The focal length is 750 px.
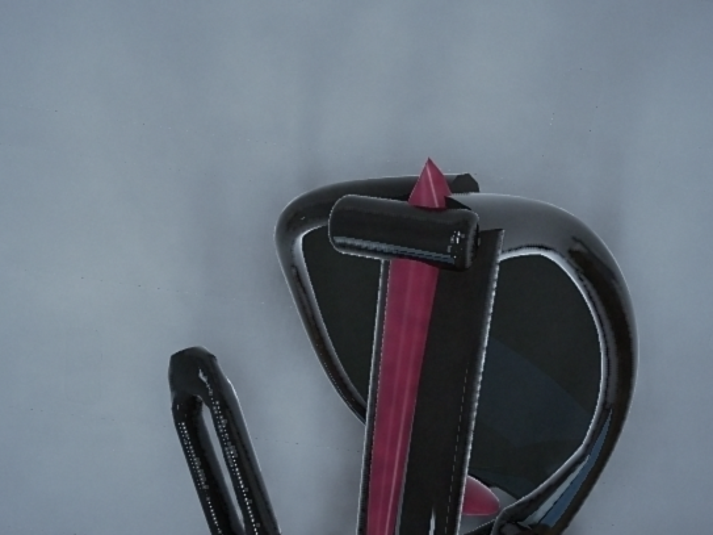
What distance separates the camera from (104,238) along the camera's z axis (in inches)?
4.20

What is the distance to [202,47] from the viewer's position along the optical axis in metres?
0.097

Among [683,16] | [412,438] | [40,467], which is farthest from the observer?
[40,467]

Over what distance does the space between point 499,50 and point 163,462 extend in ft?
0.266

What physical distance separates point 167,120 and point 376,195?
1.63 inches

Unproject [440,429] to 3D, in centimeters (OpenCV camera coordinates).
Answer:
(0.6, 1.2, 5.7)

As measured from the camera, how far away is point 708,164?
0.341ft

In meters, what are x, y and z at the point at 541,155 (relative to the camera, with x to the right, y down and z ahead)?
(0.025, -0.015, 0.103)

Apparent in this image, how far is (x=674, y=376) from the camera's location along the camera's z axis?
11.6 cm

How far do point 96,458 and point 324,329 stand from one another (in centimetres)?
4.7

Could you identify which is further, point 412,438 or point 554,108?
point 554,108

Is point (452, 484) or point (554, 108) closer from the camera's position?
point (452, 484)

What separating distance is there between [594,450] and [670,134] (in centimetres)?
4.4

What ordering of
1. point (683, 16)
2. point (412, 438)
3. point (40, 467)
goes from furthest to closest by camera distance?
point (40, 467)
point (683, 16)
point (412, 438)

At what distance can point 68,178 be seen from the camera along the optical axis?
0.103 meters

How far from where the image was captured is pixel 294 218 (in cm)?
8.1

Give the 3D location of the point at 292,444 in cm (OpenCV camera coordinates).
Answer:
(-1.0, 2.8, 12.0)

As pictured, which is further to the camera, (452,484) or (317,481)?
(317,481)

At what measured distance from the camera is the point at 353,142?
10.2cm

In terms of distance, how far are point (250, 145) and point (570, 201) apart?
45 mm

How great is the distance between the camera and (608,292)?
78 millimetres

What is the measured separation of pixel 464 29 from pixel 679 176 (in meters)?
0.036

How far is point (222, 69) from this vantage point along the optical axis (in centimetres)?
9.8
